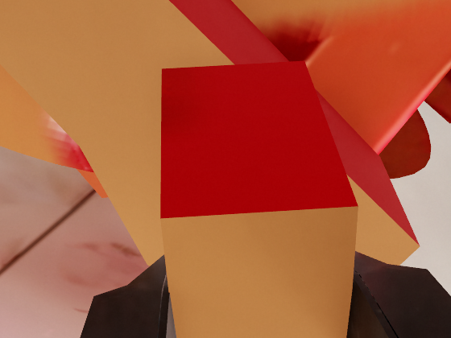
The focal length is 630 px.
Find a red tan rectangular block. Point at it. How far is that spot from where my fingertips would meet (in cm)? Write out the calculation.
Where the fingertips would meet: at (247, 258), depth: about 13.9 cm
Red tan rectangular block: at (245, 259), depth: about 9.8 cm
Forward = object depth - fingertip depth = 9.8 - 13.9 = -4.1 cm
Right of the fingertips: about -0.3 cm
Down from the fingertips: about -0.3 cm
Straight-line distance = sqrt(forward^2 + right^2 + down^2) = sqrt((-4.1)^2 + (-0.3)^2 + (-0.3)^2) = 4.1 cm
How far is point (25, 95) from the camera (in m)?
0.20
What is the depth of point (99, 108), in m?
0.15
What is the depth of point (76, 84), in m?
0.15
